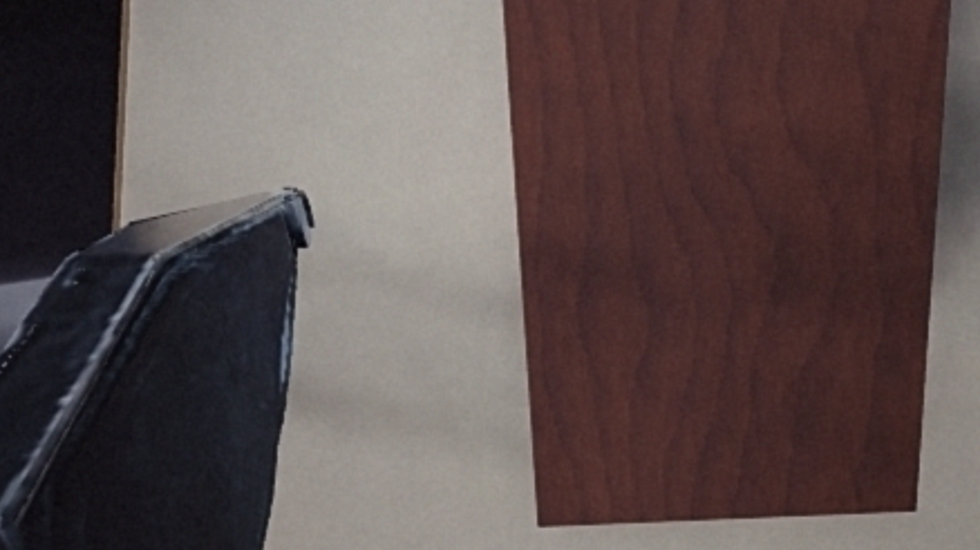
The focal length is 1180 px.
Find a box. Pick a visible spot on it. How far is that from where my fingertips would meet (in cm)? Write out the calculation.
Where the fingertips would meet: at (752, 204), depth ≈ 11.2 cm
Box: at (701, 202), depth ≈ 15.6 cm
Ahead = object depth - fingertip depth = 15.6 - 11.2 = 4.4 cm
Right of the fingertips ≈ -0.3 cm
Down from the fingertips ≈ -0.3 cm
Distance = √(ahead² + right² + down²) = √(4.4² + (-0.3)² + (-0.3)²) = 4.4 cm
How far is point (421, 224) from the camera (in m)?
0.226
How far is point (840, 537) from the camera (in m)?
0.256
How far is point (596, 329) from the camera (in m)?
0.162
